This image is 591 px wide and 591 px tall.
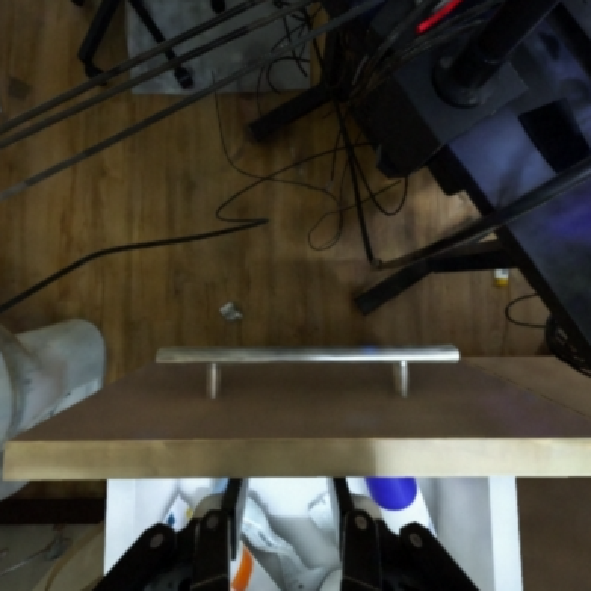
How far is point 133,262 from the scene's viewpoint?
88.1 centimetres

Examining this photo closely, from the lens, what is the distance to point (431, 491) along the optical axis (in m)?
0.21

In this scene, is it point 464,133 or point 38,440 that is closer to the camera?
point 38,440

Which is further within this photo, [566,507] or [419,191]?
[419,191]

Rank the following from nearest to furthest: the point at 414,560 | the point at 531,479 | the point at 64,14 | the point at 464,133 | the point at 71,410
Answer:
1. the point at 414,560
2. the point at 71,410
3. the point at 464,133
4. the point at 531,479
5. the point at 64,14

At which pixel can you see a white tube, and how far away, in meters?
(301, 579), 0.209 meters

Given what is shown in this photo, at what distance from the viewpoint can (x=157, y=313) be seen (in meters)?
0.90

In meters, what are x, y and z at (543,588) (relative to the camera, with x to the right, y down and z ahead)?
(0.215, 0.246, 0.241)

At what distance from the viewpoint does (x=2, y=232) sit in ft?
2.82

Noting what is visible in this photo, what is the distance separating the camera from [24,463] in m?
0.12

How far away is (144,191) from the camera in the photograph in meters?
0.86

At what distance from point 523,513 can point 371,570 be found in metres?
0.36

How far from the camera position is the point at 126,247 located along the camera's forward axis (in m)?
0.19

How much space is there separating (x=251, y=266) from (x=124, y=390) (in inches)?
29.54

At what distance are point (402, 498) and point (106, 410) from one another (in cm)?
19.8

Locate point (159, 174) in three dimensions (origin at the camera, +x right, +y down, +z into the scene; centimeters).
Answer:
(-55.7, -51.5, 85.1)

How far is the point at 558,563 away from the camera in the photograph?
0.26 metres

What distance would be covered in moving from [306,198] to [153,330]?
0.80m
